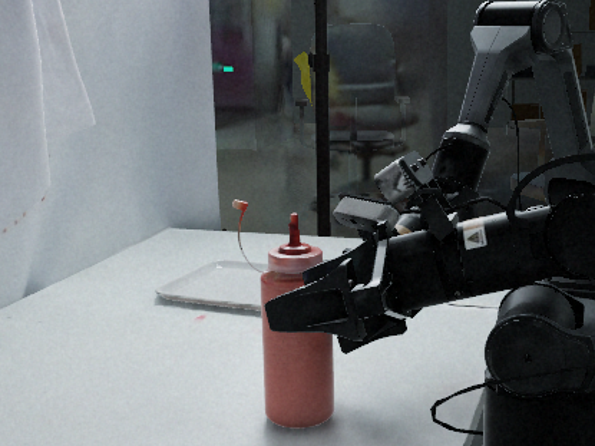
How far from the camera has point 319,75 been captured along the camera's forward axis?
7.353 ft

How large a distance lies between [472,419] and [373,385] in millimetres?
129

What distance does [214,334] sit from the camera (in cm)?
112.4

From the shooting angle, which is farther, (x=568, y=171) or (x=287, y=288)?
(x=568, y=171)

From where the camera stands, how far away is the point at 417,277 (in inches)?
25.04

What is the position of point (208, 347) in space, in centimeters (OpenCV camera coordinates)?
(-10.9, 15.4, 108.0)

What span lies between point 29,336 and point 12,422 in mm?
259

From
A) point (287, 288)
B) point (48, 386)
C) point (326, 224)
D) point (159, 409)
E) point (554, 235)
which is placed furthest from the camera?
point (326, 224)

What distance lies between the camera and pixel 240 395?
940 mm

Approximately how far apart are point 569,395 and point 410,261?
159 millimetres

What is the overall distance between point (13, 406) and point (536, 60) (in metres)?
0.696

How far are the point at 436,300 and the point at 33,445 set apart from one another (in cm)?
43.5

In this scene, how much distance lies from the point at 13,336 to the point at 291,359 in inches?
18.67

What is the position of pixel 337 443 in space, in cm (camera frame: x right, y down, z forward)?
(3.8, 20.9, 82.4)

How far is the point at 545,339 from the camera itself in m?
0.607

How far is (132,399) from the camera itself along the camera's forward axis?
3.081ft

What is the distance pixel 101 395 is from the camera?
3.127ft

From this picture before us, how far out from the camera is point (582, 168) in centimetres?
114.4

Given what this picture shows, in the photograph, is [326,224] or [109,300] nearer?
[109,300]

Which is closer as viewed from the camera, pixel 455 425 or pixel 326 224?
pixel 455 425

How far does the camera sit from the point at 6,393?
3.169 feet

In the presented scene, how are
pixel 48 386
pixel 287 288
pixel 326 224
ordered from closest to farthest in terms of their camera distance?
pixel 287 288
pixel 48 386
pixel 326 224

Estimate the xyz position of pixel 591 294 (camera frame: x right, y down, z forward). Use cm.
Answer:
(39.8, 9.7, 116.5)
